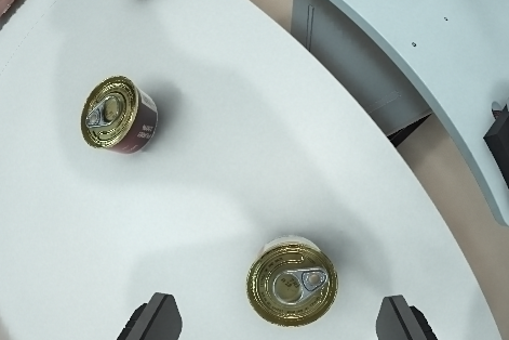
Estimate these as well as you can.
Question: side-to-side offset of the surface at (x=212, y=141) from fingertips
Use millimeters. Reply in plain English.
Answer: About 50 millimeters left, I think.

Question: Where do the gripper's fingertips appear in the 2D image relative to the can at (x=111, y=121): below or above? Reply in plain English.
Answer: In the 2D image, the gripper's fingertips are below the can at (x=111, y=121).

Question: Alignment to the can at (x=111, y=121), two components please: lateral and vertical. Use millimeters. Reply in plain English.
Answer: 112 millimeters left and 79 millimeters up, roughly.

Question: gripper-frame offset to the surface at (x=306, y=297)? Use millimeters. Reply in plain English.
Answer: It's 15 millimeters right, 23 millimeters down and 31 millimeters forward.

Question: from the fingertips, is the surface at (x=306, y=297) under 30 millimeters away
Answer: no

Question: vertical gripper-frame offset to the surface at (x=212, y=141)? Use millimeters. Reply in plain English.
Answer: Around 57 millimeters up, I think.

